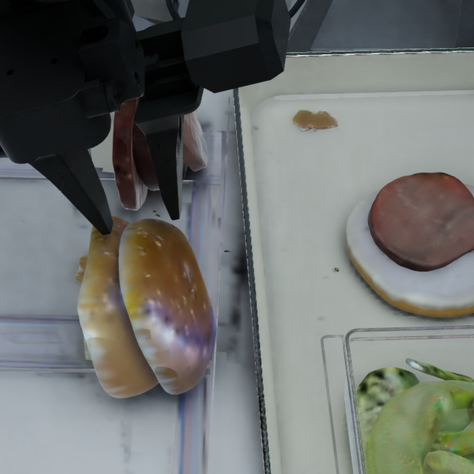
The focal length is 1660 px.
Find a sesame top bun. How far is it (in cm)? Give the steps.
Pixel: (169, 328)
Edge pixels: (139, 219), (195, 385)
Size in pixels = √((195 − 139)² + (385 − 219)²) = 175 px
Real size ≈ 8.7 cm
Depth = focal length × real size ÷ size in pixels = 1660 × 8.7 ÷ 175 = 82.5 cm
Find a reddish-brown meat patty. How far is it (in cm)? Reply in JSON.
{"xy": [434, 240], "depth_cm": 88.3}
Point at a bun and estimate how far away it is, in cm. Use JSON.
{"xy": [407, 293], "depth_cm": 87.1}
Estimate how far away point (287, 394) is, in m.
0.853
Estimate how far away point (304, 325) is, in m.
0.879
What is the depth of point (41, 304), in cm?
89.4
